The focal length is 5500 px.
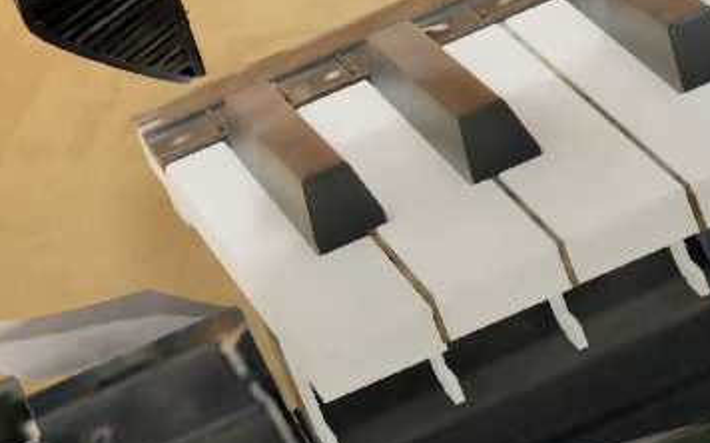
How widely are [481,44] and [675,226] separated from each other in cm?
13.0

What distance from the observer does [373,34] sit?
1055mm

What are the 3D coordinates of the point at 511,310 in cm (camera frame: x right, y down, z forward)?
(2.6, 1.5, 92.5)

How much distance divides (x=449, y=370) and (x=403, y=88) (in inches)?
3.05

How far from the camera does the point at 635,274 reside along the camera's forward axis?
0.977 metres

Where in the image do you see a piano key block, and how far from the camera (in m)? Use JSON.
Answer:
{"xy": [691, 96], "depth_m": 0.969}

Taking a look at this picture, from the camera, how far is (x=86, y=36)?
0.960m

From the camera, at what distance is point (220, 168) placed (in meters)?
1.037

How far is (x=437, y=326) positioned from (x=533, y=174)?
0.164 feet

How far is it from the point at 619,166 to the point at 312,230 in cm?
5.8

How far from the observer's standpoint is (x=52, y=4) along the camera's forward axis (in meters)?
0.950

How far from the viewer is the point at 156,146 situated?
106.4cm

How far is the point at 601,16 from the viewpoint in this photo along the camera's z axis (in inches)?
40.57

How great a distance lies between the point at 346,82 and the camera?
1056 mm

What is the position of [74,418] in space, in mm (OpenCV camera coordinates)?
(-50, 35, 980)
